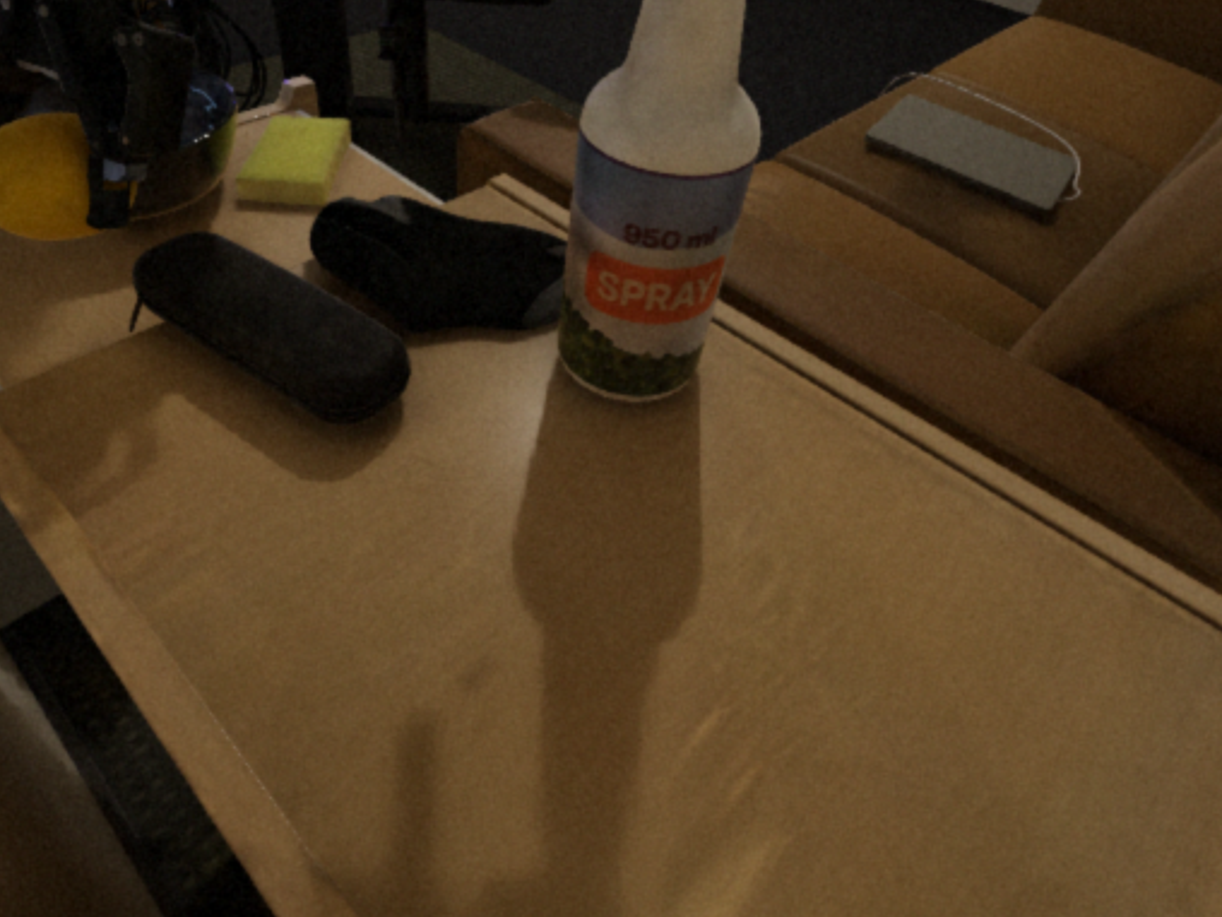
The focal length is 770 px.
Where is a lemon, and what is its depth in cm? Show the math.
Location: (49, 150)
Edge pixels: (22, 118), (37, 238)
Size in pixels = √((37 − 22)² + (238 − 118)²) = 121 px
Actual size ≈ 5.9 cm
Depth = focal length × actual size ÷ size in pixels = 770 × 5.9 ÷ 121 = 37.5 cm
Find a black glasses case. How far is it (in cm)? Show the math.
Location: (268, 306)
Edge pixels: (246, 375), (294, 274)
Size in pixels = √((294 − 246)² + (375 − 274)²) = 112 px
Actual size ≈ 6.3 cm
Depth = focal length × actual size ÷ size in pixels = 770 × 6.3 ÷ 112 = 43.3 cm
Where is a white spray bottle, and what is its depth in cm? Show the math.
Location: (669, 244)
Edge pixels: (577, 142), (752, 173)
Size in pixels = √((752 − 577)² + (173 − 142)²) = 178 px
Actual size ≈ 8.1 cm
Depth = focal length × actual size ÷ size in pixels = 770 × 8.1 ÷ 178 = 35.0 cm
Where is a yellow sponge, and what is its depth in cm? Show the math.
Location: (289, 160)
Edge pixels: (248, 157), (341, 162)
Size in pixels = √((341 − 248)² + (162 − 157)²) = 93 px
Actual size ≈ 7.3 cm
Depth = focal length × actual size ÷ size in pixels = 770 × 7.3 ÷ 93 = 60.4 cm
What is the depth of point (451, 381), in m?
0.438
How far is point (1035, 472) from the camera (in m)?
0.489
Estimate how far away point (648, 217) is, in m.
0.349
